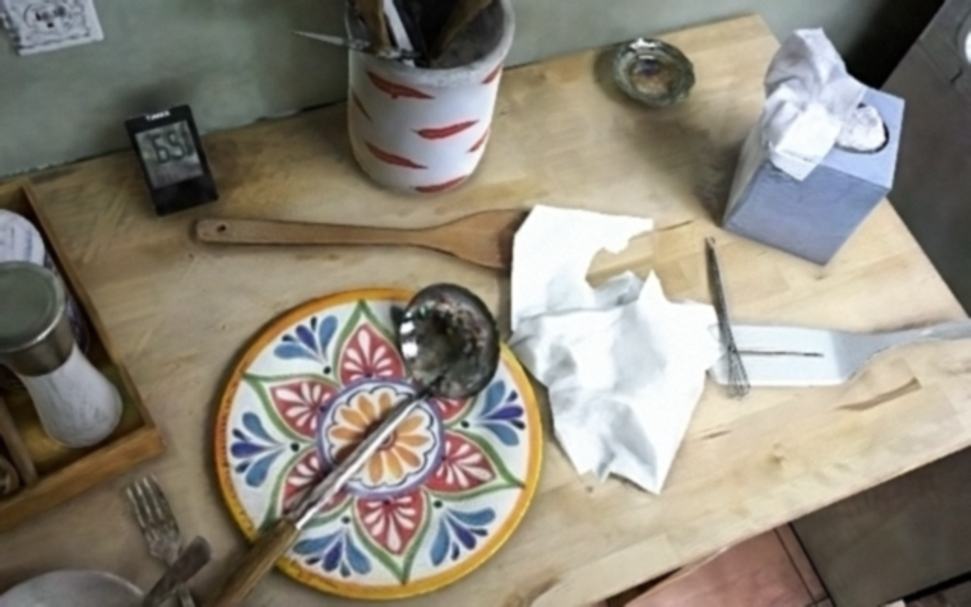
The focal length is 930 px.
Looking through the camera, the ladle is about 813 mm away.
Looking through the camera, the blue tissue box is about 822 mm away.
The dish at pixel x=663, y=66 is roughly 90 mm across.
